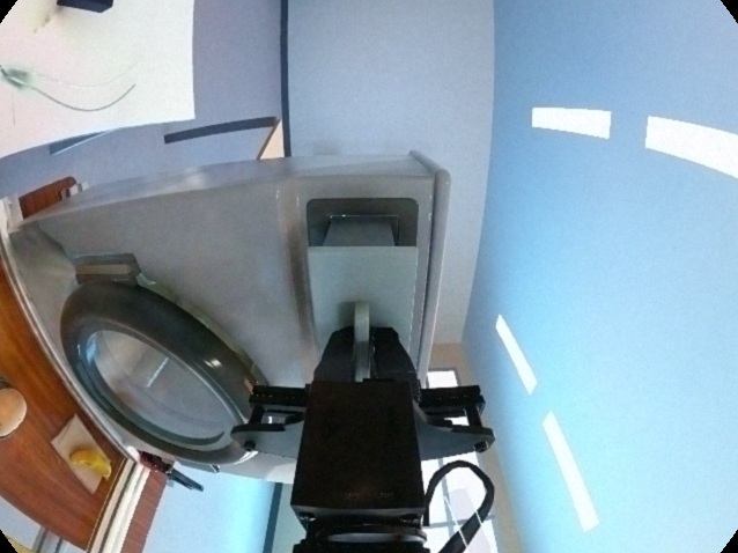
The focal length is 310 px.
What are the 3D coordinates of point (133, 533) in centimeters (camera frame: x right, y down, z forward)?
(-43.4, 47.5, 30.3)

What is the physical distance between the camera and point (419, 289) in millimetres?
215

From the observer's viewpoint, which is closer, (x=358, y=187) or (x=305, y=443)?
(x=305, y=443)

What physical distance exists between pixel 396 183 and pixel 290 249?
7.6 centimetres

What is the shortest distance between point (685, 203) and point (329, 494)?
2.016 metres

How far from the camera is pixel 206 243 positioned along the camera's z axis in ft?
0.582

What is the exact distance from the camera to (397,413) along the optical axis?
2.82 inches

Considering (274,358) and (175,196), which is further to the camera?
(274,358)

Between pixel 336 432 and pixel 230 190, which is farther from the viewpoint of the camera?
pixel 230 190

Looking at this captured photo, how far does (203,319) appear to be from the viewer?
1.139 ft

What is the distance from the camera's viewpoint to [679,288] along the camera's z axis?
42.62 inches

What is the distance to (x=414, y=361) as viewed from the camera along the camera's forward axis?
250mm

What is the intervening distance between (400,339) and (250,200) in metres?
0.115

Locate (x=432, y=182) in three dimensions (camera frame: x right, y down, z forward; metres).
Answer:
(0.038, -0.057, 0.179)

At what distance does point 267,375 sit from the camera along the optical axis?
0.767 feet

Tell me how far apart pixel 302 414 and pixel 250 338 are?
138 millimetres

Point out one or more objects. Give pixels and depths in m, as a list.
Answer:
- yellow banana [93, 455]: 0.267 m
- washing machine door [130, 360]: 0.223 m
- beige cloth [69, 434]: 0.250 m

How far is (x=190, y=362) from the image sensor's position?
0.192 meters
